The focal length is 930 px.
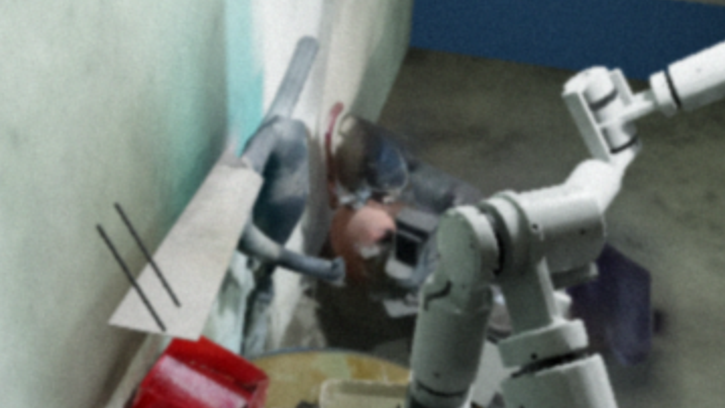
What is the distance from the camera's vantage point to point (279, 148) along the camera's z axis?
66.08 inches

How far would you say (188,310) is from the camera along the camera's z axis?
1225mm

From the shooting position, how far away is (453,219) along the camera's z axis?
62.2cm

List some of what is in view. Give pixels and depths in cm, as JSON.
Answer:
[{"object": "red plastic housing", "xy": [170, 380], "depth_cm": 136.7}]

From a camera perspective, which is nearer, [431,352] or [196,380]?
[431,352]

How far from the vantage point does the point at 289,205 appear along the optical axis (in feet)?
5.763

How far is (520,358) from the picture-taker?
609mm

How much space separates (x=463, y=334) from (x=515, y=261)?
67 mm

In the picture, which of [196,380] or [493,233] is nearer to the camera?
[493,233]

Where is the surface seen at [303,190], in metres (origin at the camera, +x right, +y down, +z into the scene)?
(-0.112, -0.024, 1.775)

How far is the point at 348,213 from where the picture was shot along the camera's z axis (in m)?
2.271

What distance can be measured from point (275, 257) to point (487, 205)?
107.7cm

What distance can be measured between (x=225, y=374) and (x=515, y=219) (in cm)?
91.1

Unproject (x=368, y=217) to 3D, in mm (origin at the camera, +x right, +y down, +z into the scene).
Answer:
(15, 32, 2209)

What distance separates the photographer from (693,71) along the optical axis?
4.304 ft

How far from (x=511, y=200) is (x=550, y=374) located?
119 millimetres

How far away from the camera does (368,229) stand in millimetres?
2200

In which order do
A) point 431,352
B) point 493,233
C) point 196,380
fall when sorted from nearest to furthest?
1. point 493,233
2. point 431,352
3. point 196,380
